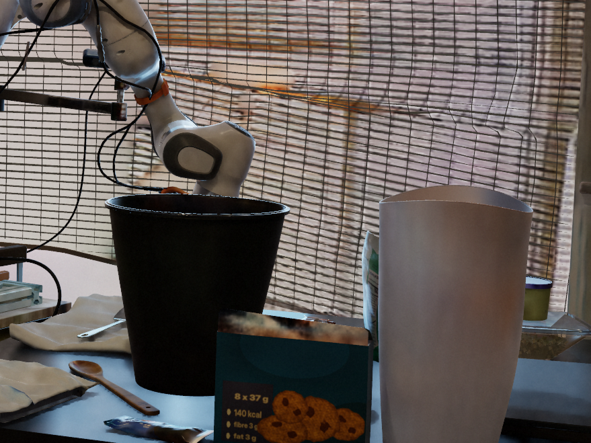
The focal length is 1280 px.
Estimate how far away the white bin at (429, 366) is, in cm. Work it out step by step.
Physical size ≈ 17.8 cm
Edge pixels: (377, 313), (523, 315)
Apparent size = sqrt((523 - 377)^2 + (315 - 313)^2) = 146 px
Depth = focal length * physical size / apparent size = 1280 * 17.8 / 146 = 156.1 cm
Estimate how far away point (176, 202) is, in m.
2.03
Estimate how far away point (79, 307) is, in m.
2.33
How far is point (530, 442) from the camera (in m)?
1.68
